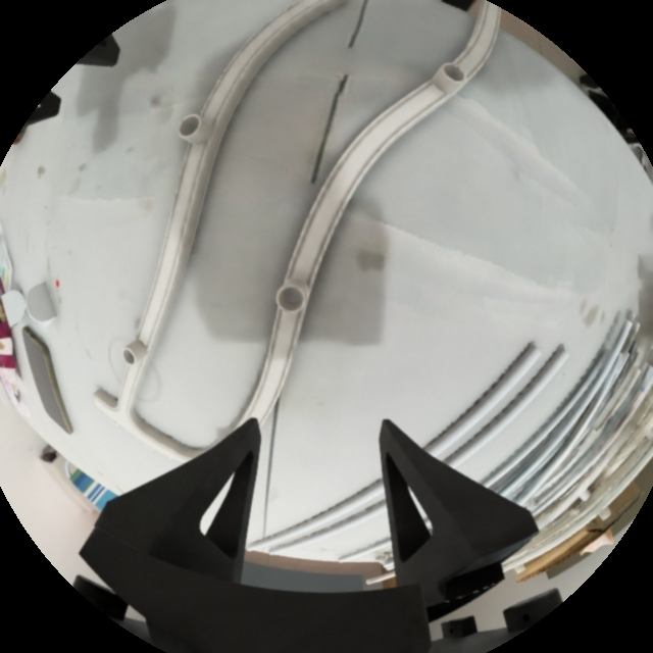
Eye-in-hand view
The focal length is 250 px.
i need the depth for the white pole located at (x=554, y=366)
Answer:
14.5 centimeters.
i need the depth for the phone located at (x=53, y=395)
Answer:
18.5 centimeters.
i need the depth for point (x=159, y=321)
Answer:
13.7 centimeters.
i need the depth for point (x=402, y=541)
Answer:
6.6 centimeters.
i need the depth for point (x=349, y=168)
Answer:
10.3 centimeters.
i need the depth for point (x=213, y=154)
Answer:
10.7 centimeters.
